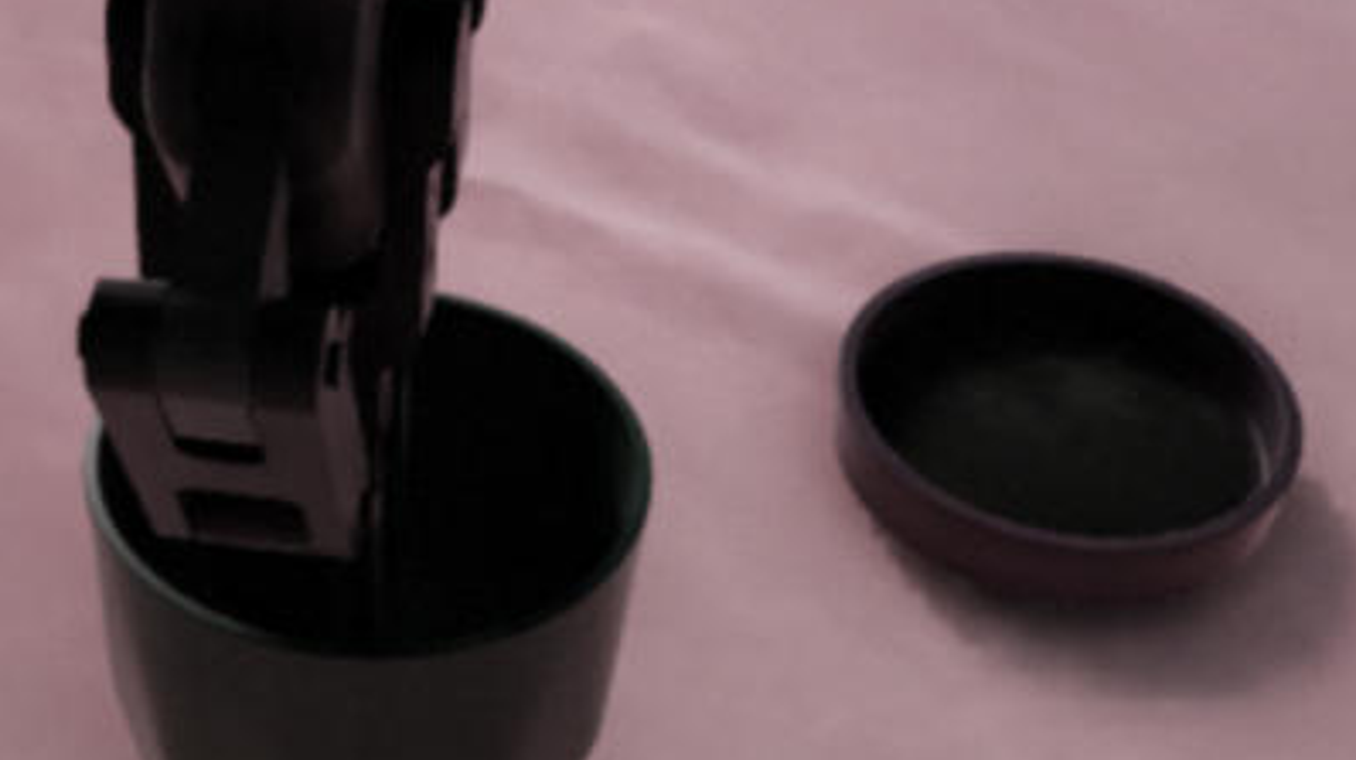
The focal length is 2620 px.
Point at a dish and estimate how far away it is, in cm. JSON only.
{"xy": [955, 386], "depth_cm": 48.1}
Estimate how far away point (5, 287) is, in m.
0.489
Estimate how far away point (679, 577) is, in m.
0.446
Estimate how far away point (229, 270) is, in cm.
26.7
